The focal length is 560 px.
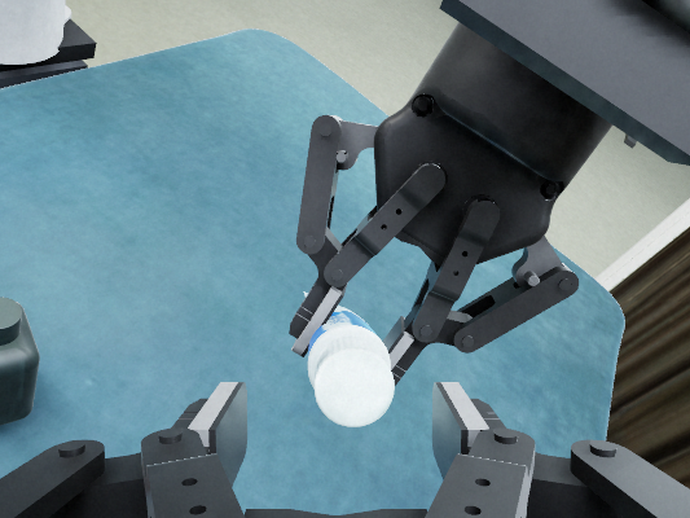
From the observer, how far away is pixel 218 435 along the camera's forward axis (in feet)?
0.42

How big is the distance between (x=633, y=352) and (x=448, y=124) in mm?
1064

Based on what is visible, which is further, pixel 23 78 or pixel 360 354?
pixel 23 78

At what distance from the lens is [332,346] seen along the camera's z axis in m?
0.21

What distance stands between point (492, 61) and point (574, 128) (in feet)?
0.13

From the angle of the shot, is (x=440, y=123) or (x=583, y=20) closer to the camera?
(x=583, y=20)

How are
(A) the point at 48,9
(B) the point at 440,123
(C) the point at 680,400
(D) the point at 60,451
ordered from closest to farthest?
(D) the point at 60,451, (B) the point at 440,123, (A) the point at 48,9, (C) the point at 680,400

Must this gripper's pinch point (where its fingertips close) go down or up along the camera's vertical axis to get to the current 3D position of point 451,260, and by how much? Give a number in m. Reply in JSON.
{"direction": "up", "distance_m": 0.045}

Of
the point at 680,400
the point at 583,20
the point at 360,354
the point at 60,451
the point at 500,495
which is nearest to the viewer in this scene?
the point at 500,495

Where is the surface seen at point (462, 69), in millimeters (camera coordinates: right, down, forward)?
(44, -70, 206)

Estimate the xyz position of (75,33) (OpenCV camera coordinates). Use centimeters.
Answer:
(-29.6, -24.9, 61.5)

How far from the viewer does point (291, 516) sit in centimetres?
9.4

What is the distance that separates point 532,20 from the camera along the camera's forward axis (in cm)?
15.4

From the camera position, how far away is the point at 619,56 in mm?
154

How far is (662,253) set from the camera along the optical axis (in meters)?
1.11

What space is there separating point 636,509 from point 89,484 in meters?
0.10

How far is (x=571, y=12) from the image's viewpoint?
15.2cm

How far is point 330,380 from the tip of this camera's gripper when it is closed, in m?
0.04

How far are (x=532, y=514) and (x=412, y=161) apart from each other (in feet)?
0.49

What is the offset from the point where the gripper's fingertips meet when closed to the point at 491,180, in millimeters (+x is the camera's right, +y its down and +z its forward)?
(62, -78, 69)

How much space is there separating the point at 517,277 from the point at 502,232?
24 mm

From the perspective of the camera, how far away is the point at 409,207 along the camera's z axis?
23.0cm

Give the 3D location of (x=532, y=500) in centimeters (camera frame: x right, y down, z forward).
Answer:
(3.8, 4.9, 11.3)

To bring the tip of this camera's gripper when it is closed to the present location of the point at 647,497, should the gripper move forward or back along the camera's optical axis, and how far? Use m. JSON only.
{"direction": "back", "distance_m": 0.066}

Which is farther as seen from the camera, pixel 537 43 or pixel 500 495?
pixel 537 43

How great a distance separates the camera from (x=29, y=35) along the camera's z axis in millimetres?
543

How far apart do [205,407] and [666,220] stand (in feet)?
3.86
